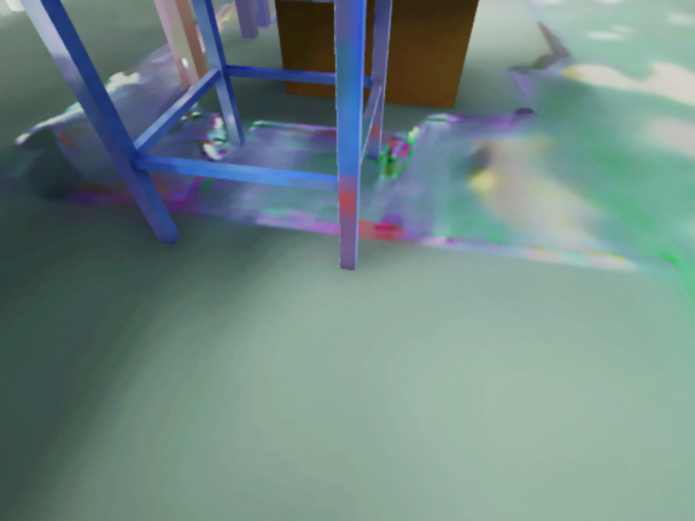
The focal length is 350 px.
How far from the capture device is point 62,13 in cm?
31.8

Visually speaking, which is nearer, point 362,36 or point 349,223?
point 362,36

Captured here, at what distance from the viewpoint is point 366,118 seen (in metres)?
0.486

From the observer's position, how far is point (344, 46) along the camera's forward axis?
283 mm

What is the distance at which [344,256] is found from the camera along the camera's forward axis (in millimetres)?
478

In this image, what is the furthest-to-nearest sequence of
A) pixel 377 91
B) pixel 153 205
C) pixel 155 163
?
pixel 377 91, pixel 153 205, pixel 155 163

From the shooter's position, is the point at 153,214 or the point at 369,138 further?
the point at 369,138

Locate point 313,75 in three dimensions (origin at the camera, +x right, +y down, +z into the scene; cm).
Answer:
(-5.7, -30.7, 58.0)

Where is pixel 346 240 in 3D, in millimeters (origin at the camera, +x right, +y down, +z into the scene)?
(-1, -27, 454)

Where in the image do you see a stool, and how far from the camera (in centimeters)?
(135,161), 42.1 centimeters

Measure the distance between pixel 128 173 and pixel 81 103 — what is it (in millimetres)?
87

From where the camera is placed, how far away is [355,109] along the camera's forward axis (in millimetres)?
320

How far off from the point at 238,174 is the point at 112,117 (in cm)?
14.5

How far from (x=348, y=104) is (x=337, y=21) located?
0.065 metres

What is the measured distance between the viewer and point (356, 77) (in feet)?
0.983

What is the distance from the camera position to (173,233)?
52.4 cm

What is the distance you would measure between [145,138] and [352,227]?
0.292 m

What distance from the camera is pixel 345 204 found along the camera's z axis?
40.8cm
